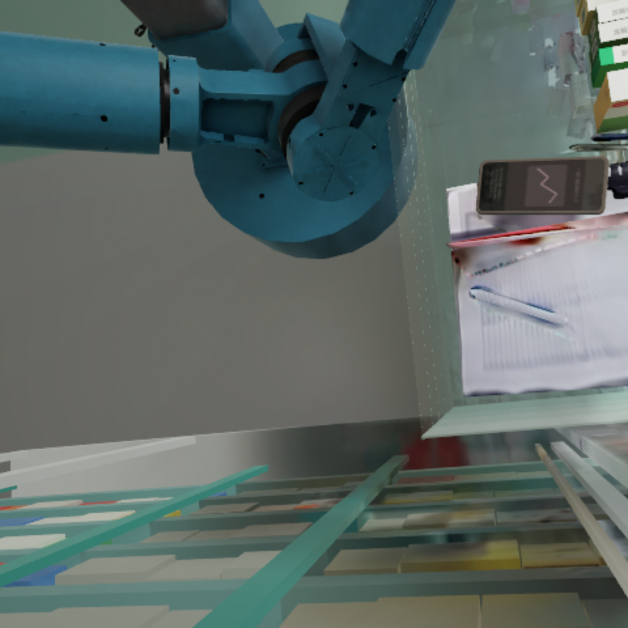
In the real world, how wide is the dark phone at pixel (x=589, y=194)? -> Around 7.4 cm
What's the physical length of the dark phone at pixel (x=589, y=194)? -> Around 16.2 cm
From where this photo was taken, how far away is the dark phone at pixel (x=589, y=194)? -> Around 77.9 cm
